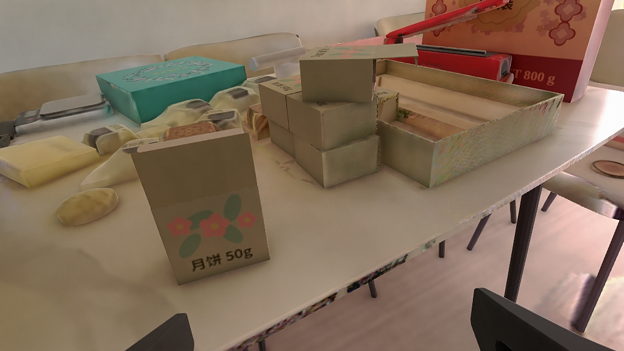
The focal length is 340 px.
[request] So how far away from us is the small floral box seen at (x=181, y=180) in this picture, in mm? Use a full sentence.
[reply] Seen from the camera, the small floral box seen at (x=181, y=180) lies at a depth of 269 mm.
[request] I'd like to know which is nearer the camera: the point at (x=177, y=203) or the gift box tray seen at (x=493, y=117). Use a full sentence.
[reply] Between the point at (x=177, y=203) and the gift box tray seen at (x=493, y=117), the lens is nearest to the point at (x=177, y=203).
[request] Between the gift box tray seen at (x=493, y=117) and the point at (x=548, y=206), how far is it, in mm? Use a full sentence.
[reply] Between the point at (x=548, y=206) and the gift box tray seen at (x=493, y=117), the distance is 1235 mm.
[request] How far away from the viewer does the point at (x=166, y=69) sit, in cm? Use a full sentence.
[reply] Looking through the camera, the point at (x=166, y=69) is about 83.2 cm away.
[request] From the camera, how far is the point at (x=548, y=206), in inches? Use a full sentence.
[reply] The point at (x=548, y=206) lies at roughly 60.1 in from the camera.
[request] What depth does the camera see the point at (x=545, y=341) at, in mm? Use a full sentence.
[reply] The camera sees the point at (x=545, y=341) at a depth of 72 mm.
